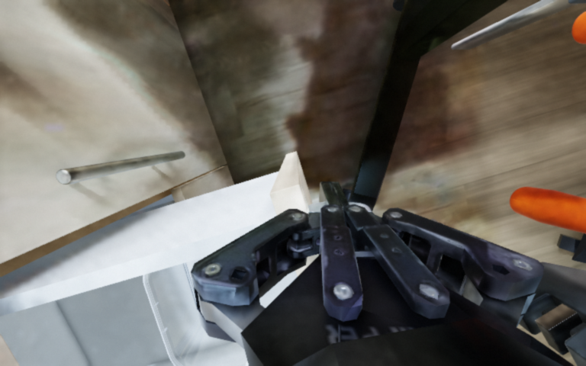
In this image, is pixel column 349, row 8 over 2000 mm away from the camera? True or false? false
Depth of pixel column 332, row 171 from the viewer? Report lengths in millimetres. About 841 mm.
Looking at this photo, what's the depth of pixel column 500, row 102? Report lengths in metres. Close to 0.800 m.
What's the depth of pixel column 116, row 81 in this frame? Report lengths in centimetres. Close to 34.4 cm.
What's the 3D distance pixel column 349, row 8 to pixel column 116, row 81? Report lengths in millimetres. I'd say 687 mm.
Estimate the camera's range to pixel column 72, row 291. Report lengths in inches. Around 6.9 in.
